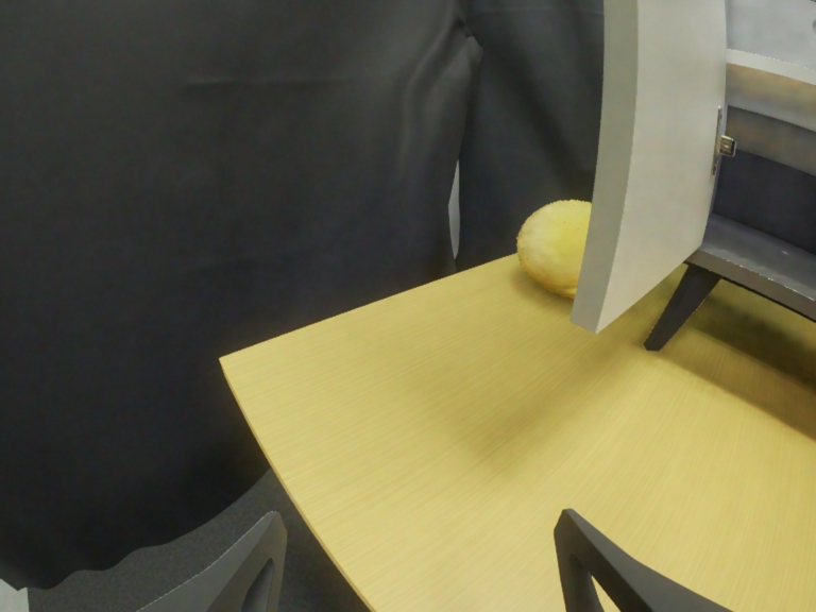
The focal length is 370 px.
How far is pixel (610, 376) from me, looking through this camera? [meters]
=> 0.331
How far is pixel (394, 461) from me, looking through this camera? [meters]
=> 0.254
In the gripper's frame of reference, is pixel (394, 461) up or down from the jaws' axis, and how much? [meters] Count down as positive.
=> 0.095
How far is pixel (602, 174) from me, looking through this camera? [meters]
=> 0.127
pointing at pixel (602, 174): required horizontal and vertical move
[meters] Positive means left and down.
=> -0.073, -0.105
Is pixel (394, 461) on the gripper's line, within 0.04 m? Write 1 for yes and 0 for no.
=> 0
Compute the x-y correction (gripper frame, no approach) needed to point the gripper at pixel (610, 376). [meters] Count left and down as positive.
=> -0.198, 0.083
